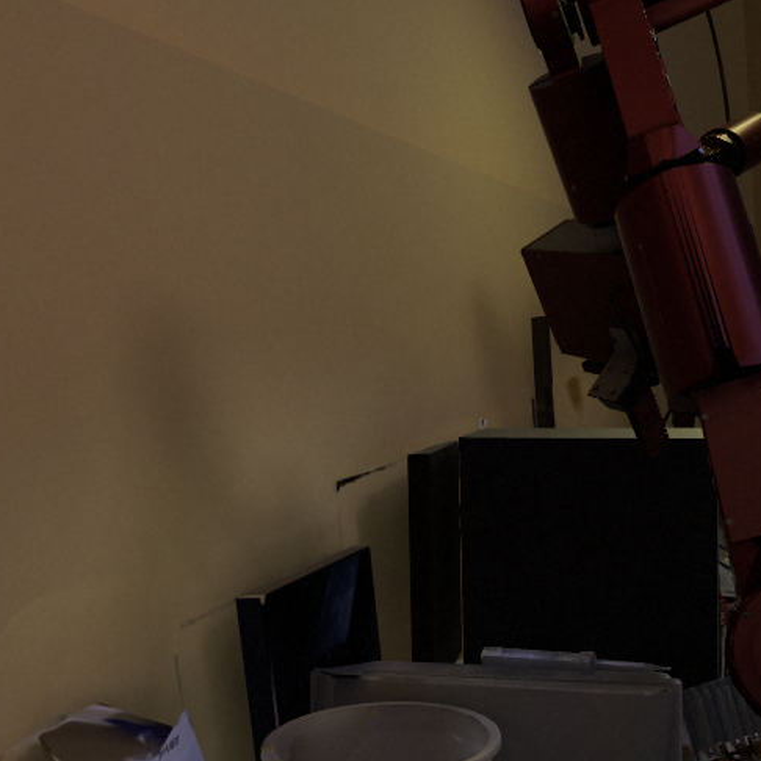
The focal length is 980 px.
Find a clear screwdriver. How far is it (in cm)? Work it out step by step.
Pixel: (501, 661)
Edge pixels: (480, 658), (670, 667)
Apparent size = √((670 − 480)² + (667 − 658)²) = 190 px
Real size ≈ 13.5 cm
Depth = focal length × real size / apparent size = 980 × 13.5 / 190 = 69.6 cm
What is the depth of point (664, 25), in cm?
50.7
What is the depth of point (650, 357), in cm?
60.9
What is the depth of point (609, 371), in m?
0.626
